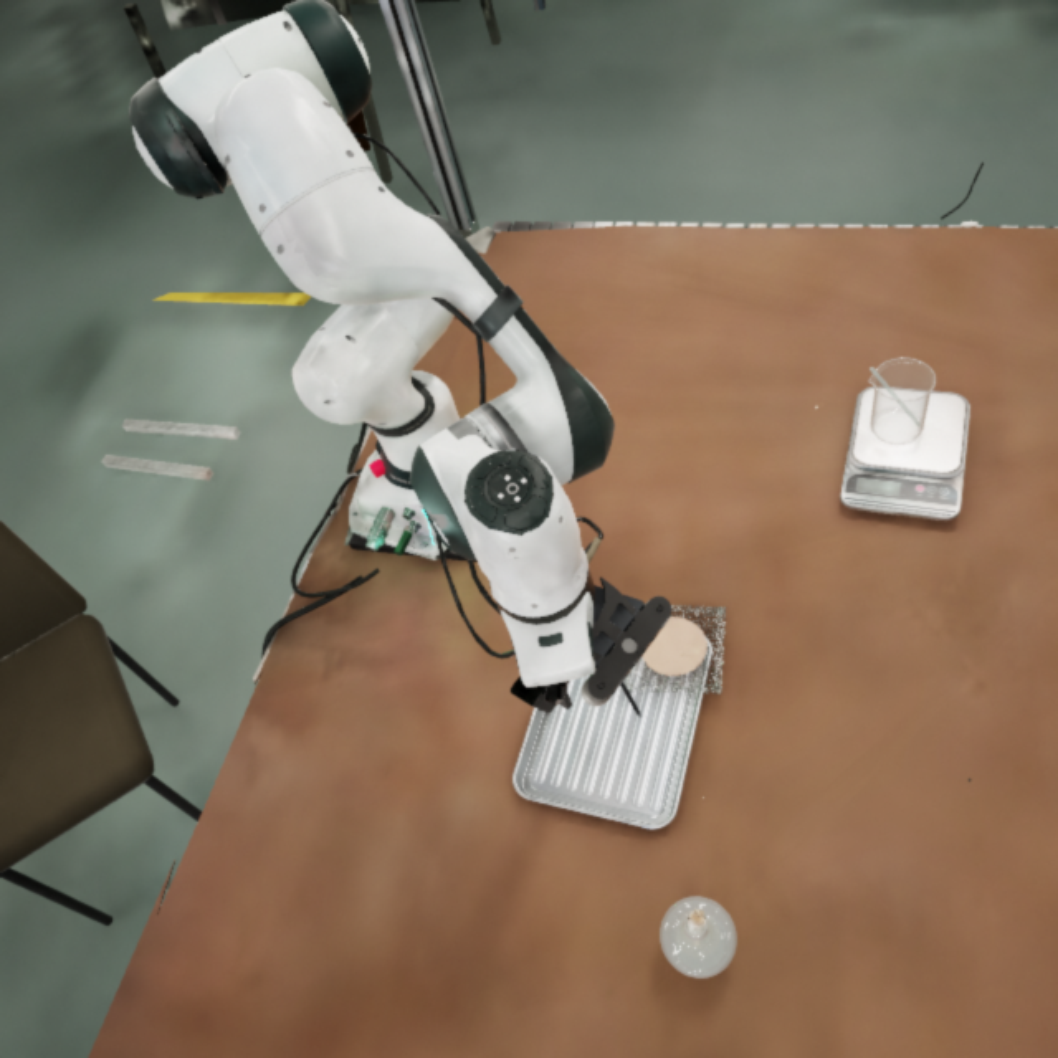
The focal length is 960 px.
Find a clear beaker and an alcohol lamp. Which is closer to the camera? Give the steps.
Clear beaker: at (893, 420), depth ≈ 124.8 cm
Alcohol lamp: at (691, 923), depth ≈ 93.4 cm
Compare the depths: 93.4 < 124.8
Answer: alcohol lamp
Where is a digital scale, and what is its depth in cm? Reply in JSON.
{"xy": [929, 493], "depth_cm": 125.4}
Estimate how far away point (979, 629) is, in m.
1.160
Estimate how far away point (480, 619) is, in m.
1.308
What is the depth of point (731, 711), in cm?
116.1
